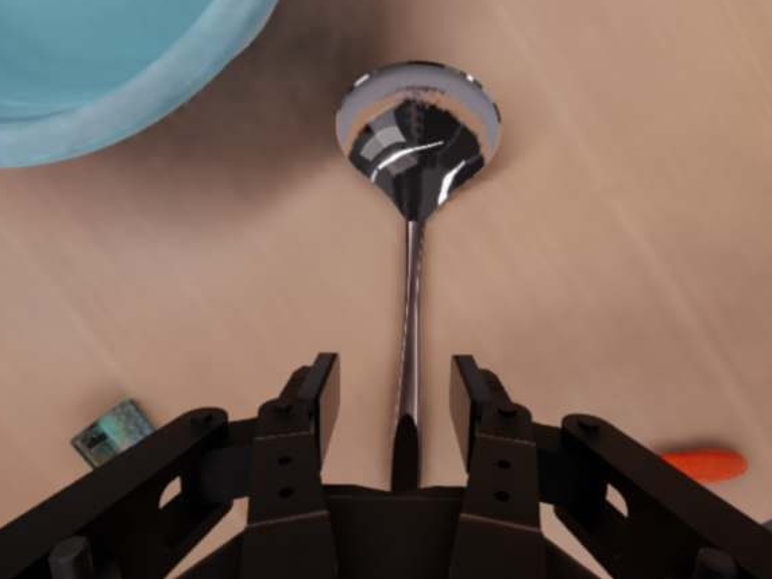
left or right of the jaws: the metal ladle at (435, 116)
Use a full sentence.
Measured against the claw, the metal ladle at (435, 116) lies right.
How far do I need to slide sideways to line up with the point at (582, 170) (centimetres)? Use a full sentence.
With respect to the gripper tips, the lateral displacement of the point at (582, 170) is 9.4 cm to the right.
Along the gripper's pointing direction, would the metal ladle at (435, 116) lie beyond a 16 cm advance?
No.
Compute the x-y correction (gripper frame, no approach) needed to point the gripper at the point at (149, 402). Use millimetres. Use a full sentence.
Aligning the claw with the point at (149, 402) in the tool frame takes 146 mm to the left and 59 mm down.
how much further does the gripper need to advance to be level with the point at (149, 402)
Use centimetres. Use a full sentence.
Moving straight along its axis, the tool tip reaches the level of the point at (149, 402) after 10.0 cm.
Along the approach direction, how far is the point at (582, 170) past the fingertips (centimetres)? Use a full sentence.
Along the gripper's pointing direction, the point at (582, 170) lies ahead of the fingertips by 8.7 cm.
